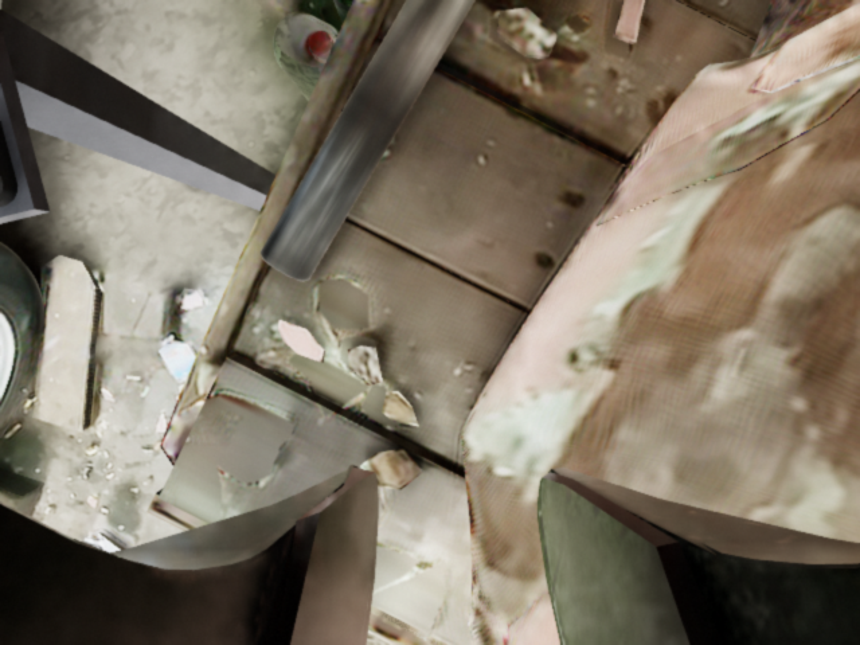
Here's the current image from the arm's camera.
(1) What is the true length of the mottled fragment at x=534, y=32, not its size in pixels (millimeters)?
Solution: About 31 mm.
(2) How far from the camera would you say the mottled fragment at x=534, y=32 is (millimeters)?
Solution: About 294 mm.
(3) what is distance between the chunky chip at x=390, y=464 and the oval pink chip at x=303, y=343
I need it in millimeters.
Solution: About 78 mm.
